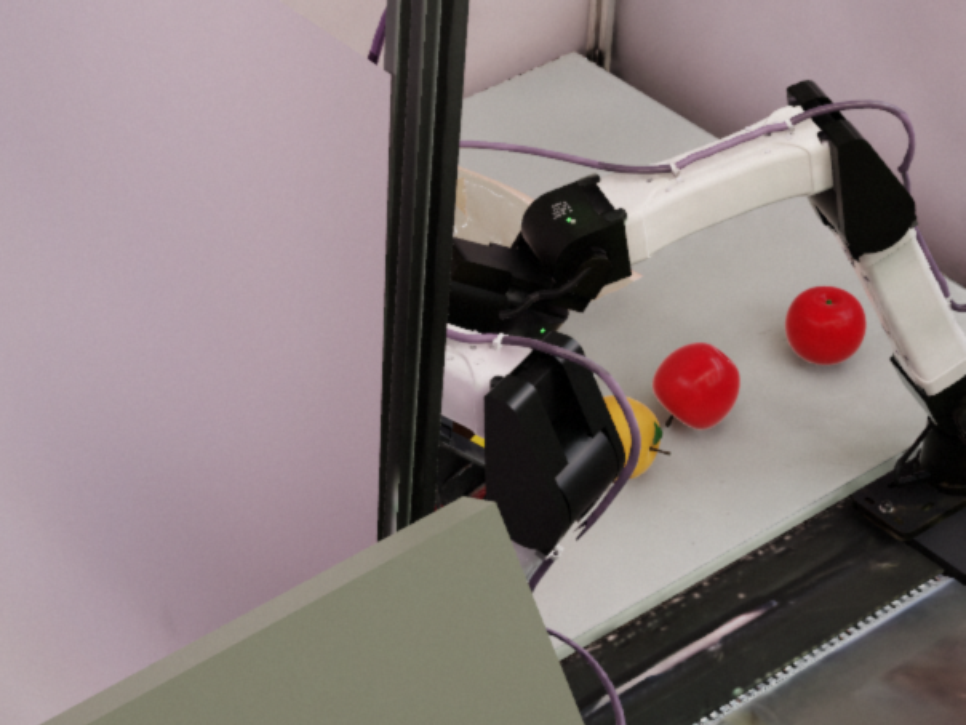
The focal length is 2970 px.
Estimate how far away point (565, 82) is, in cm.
321.6
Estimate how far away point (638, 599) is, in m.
2.566
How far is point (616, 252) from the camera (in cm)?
232.7
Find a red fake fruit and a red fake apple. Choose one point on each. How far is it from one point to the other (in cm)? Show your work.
Red fake fruit: pixel (693, 391), depth ~ 269.9 cm
Red fake apple: pixel (824, 320), depth ~ 278.3 cm
Gap in the image plane ~ 14.9 cm
Depth gap = 278.3 - 269.9 = 8.4 cm
Straight-line distance = sqrt(gap in the image plane**2 + depth gap**2) = sqrt(14.9**2 + 8.4**2) = 17.1 cm
